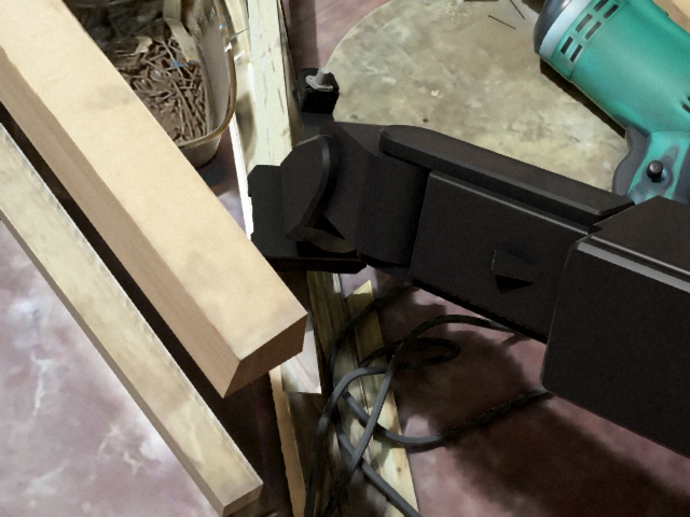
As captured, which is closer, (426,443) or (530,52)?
(426,443)

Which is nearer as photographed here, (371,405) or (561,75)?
(371,405)

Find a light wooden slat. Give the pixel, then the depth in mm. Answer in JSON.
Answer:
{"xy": [270, 79], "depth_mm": 888}

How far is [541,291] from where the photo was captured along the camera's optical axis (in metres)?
0.57

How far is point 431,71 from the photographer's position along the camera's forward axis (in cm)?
97.8

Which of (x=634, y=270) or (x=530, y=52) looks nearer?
(x=634, y=270)

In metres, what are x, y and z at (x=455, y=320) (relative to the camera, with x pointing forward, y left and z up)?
(0.853, -0.085, -0.048)

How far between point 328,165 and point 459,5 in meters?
0.41

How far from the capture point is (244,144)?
957 mm

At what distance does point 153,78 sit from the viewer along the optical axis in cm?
100.0

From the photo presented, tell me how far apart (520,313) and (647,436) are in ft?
0.32

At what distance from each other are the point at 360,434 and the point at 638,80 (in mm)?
364

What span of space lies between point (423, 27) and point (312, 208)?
37.3 centimetres

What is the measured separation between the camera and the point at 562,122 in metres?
0.96

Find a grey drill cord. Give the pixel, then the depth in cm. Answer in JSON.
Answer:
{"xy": [344, 381], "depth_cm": 83.7}

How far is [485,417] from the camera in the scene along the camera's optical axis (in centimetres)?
87.5

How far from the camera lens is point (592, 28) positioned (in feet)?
2.99

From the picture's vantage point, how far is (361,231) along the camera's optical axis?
2.076 feet

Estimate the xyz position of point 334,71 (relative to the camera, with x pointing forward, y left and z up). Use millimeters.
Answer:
(973, 9, 164)
